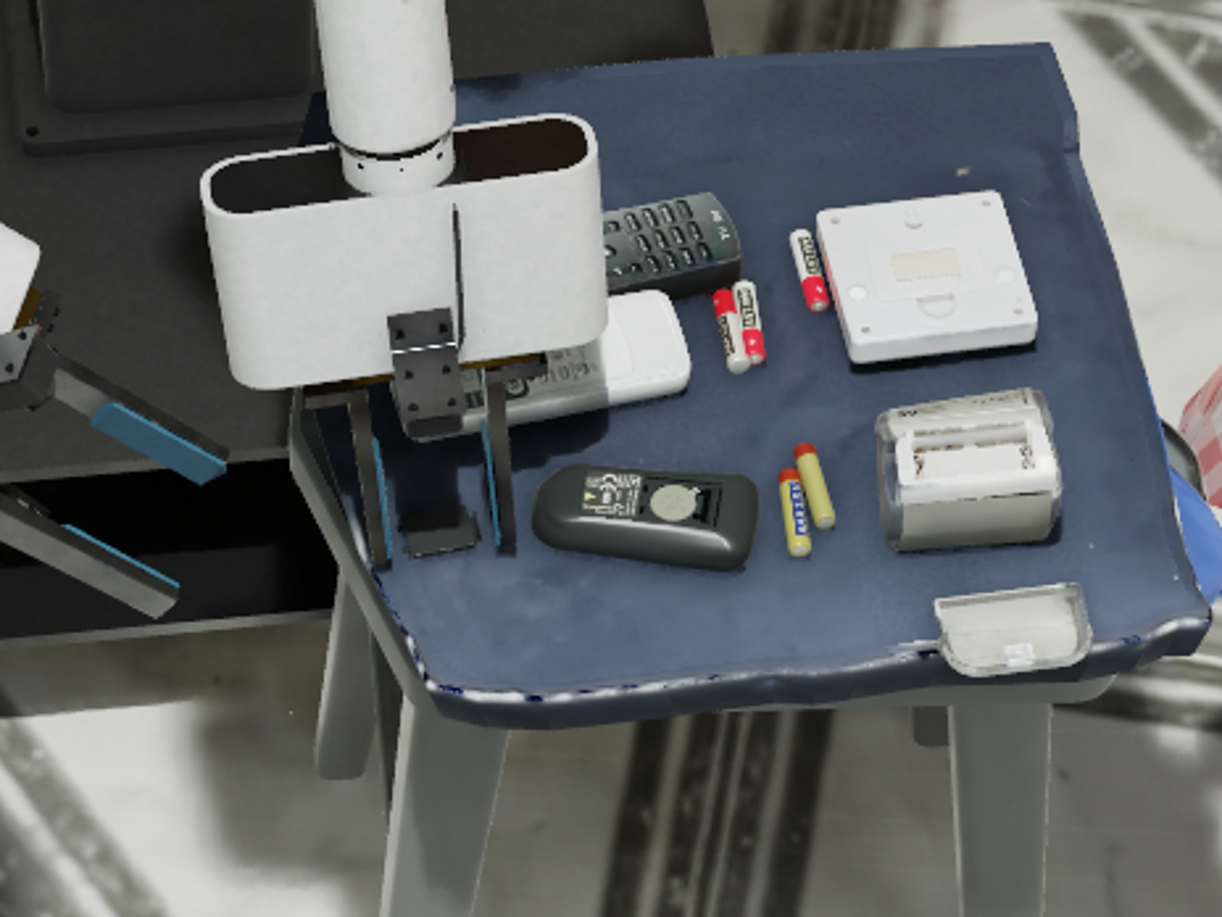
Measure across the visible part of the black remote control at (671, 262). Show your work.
Actual size ≈ 4.6 cm
Edges: (660, 203), (679, 299)
Size in pixels = √((679 - 660)² + (299 - 203)²) = 98 px
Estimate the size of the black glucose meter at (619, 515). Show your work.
Actual size ≈ 9.8 cm
Edges: (532, 511), (758, 523)
Size in pixels = √((758 - 532)² + (523 - 511)²) = 226 px
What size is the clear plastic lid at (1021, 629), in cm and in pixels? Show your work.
Actual size ≈ 6.4 cm
Edges: (940, 640), (1090, 621)
Size in pixels = √((1090 - 940)² + (640 - 621)²) = 151 px
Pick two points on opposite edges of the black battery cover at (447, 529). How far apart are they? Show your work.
Actual size ≈ 3.3 cm
Edges: (406, 537), (478, 524)
Size in pixels = √((478 - 406)² + (537 - 524)²) = 73 px
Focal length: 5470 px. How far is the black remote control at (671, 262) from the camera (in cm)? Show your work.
Depth = focal length × actual size / size in pixels = 5470 × 4.6 / 98 = 256.8 cm
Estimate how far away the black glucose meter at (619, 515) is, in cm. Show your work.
Depth = focal length × actual size / size in pixels = 5470 × 9.8 / 226 = 237.2 cm
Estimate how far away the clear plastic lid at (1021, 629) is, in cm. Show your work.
Depth = focal length × actual size / size in pixels = 5470 × 6.4 / 151 = 231.8 cm
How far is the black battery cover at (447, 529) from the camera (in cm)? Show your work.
Depth = focal length × actual size / size in pixels = 5470 × 3.3 / 73 = 247.3 cm
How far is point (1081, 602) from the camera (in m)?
2.345
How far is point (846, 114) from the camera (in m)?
2.530
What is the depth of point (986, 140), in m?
2.519
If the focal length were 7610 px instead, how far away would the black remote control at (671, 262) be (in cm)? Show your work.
Depth = focal length × actual size / size in pixels = 7610 × 4.6 / 98 = 357.2 cm
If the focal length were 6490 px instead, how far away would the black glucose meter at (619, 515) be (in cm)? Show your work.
Depth = focal length × actual size / size in pixels = 6490 × 9.8 / 226 = 281.4 cm
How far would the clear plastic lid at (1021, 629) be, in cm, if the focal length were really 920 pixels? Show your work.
Depth = focal length × actual size / size in pixels = 920 × 6.4 / 151 = 39.0 cm
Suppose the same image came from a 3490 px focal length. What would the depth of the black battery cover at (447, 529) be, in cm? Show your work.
Depth = focal length × actual size / size in pixels = 3490 × 3.3 / 73 = 157.8 cm
